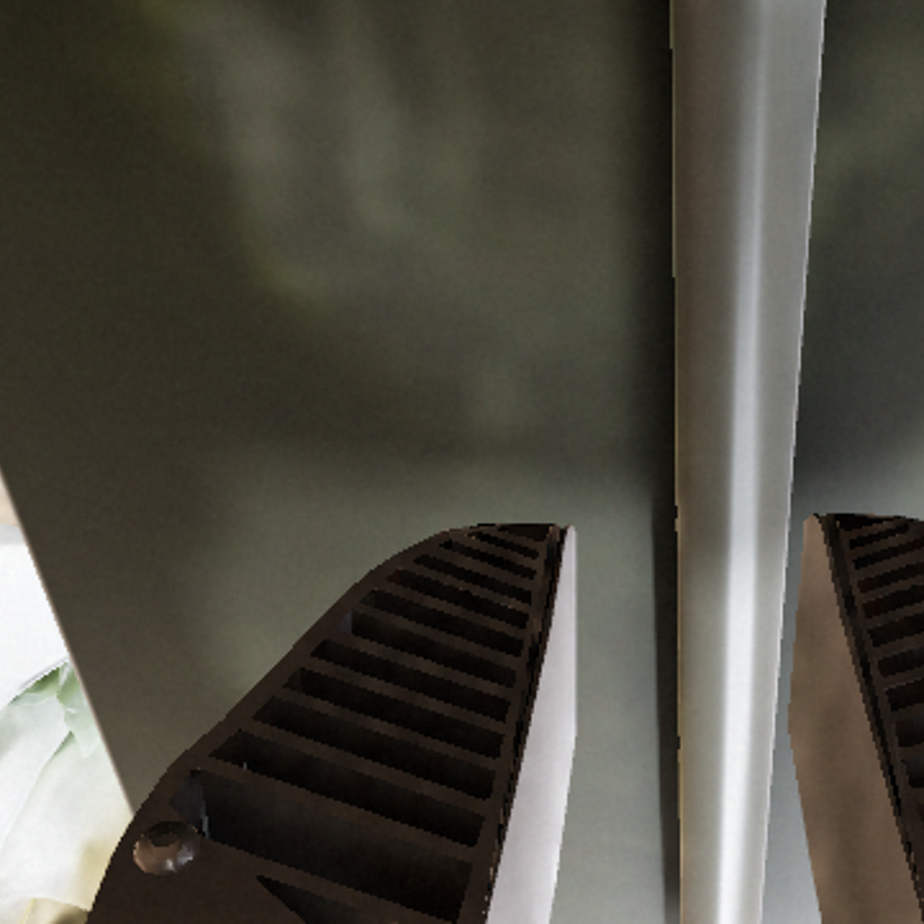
sideways offset of point (589, 868) from fingertips	Left 0.015 meters.
point (735, 835) left-right offset relative to the gripper	Right 0.009 meters.
forward gap from fingertips along the gripper's pointing direction to point (589, 868)	0.086 meters.
